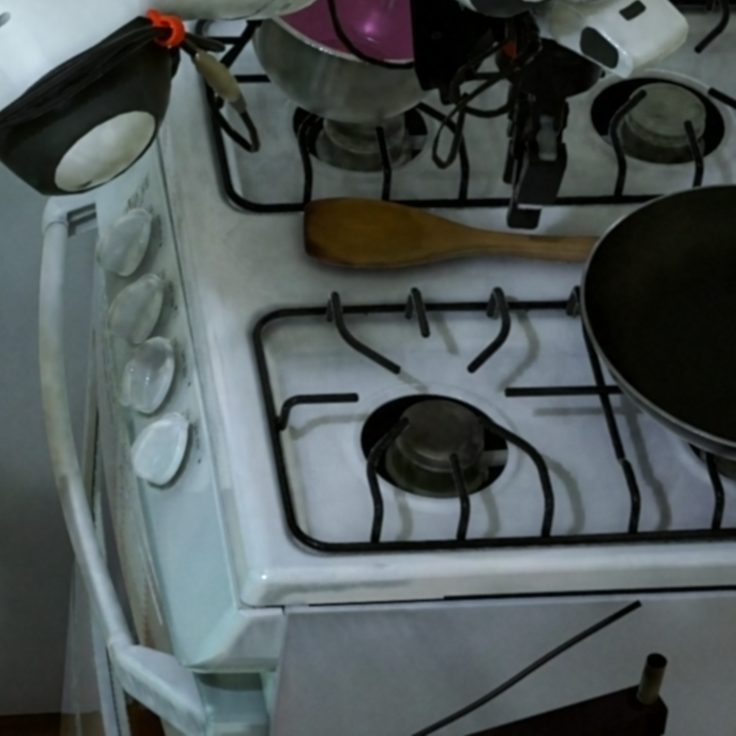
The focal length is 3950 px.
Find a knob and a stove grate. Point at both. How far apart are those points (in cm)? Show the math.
Knob: pixel (139, 304), depth ≈ 283.5 cm
Stove grate: pixel (217, 127), depth ≈ 291.4 cm
Difference in the image plane ≈ 14.0 cm
Depth difference = 291.4 - 283.5 = 7.9 cm
Total distance = √(difference in the image plane² + depth difference²) = √(14.0² + 7.9²) = 16.1 cm
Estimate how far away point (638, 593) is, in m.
2.63
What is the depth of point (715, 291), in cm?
276.9
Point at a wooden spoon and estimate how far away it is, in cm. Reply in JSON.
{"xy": [351, 224], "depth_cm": 283.6}
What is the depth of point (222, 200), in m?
2.86
